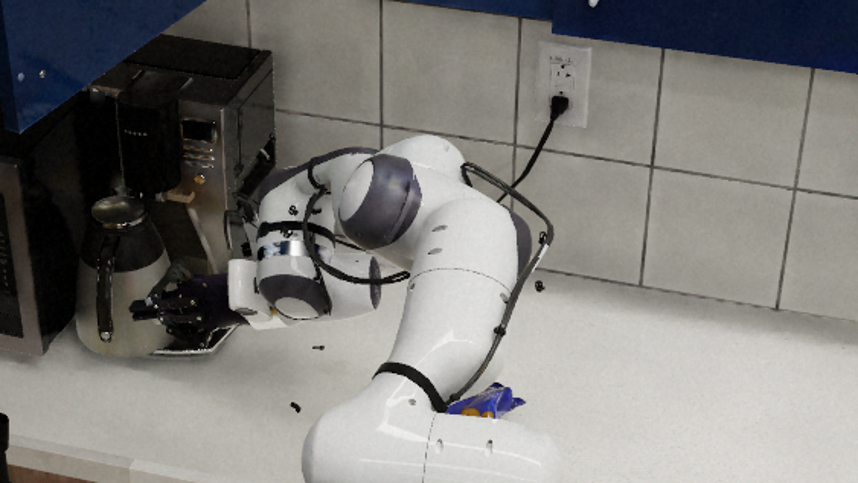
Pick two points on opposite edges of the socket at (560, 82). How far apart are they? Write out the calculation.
True size: about 7.5 cm
Opposite edges: (536, 81), (589, 85)
Size in the image = sqrt((589 - 536)^2 + (85 - 81)^2) = 53 px
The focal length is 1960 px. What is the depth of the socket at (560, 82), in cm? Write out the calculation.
Depth = focal length * true size / size in the image = 1960 * 7.5 / 53 = 277.4 cm
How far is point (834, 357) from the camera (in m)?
2.771
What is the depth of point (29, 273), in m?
2.650
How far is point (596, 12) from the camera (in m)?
2.269
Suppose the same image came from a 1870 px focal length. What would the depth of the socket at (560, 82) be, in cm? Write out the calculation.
Depth = focal length * true size / size in the image = 1870 * 7.5 / 53 = 264.6 cm
